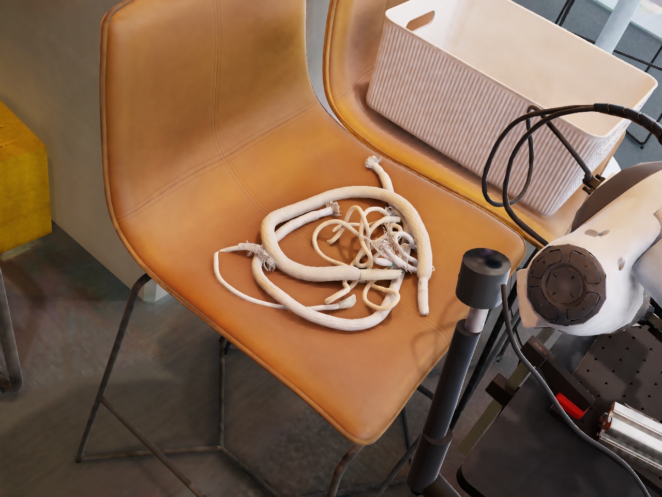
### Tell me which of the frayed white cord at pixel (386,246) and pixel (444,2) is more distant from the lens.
pixel (444,2)

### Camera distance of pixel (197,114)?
roughly 99.7cm

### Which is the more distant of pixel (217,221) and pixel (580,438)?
pixel (217,221)

